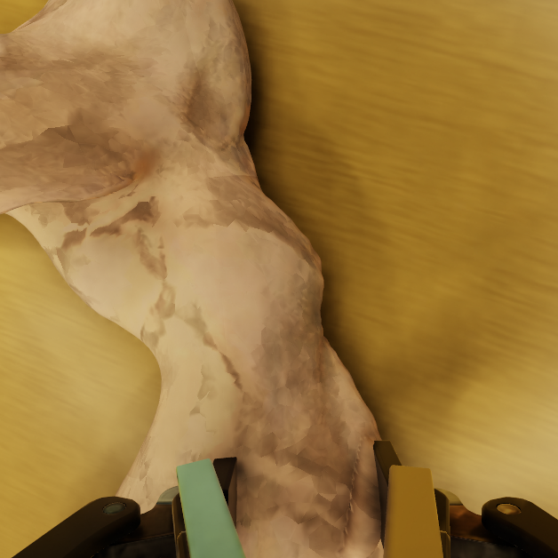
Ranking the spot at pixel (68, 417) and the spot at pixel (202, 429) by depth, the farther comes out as the spot at pixel (68, 417).
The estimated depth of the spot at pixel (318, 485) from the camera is 163 millimetres.
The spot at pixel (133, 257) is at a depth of 179 millimetres.
